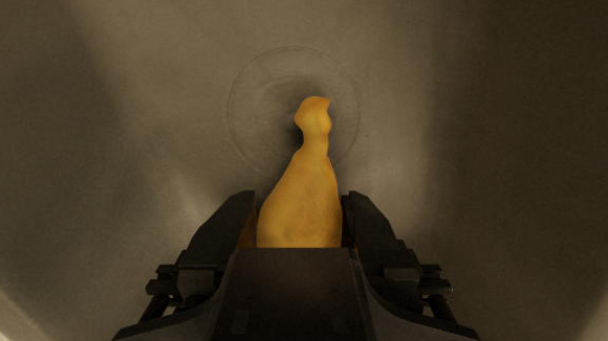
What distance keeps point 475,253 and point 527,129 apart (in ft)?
0.209

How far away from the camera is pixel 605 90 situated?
61 millimetres

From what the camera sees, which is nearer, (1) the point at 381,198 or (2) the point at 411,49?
(2) the point at 411,49

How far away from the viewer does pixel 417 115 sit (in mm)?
116

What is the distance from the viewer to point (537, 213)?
0.083m

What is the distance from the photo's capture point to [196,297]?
0.078 metres

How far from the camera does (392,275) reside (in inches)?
3.00

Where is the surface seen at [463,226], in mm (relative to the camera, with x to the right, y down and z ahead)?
(78, 27, 123)

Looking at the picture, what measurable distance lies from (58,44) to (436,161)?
0.154 m

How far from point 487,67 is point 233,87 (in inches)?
3.89

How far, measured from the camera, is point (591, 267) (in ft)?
0.228

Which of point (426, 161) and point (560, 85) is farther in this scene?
point (426, 161)

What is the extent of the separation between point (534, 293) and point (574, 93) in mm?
68

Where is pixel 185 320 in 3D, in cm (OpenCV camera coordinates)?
(-3.0, 3.7, 6.3)

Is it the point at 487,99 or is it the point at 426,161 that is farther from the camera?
the point at 426,161

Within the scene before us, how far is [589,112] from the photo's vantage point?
0.211 feet

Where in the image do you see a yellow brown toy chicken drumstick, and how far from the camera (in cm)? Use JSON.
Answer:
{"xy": [306, 192], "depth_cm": 10.5}

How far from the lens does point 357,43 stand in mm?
102
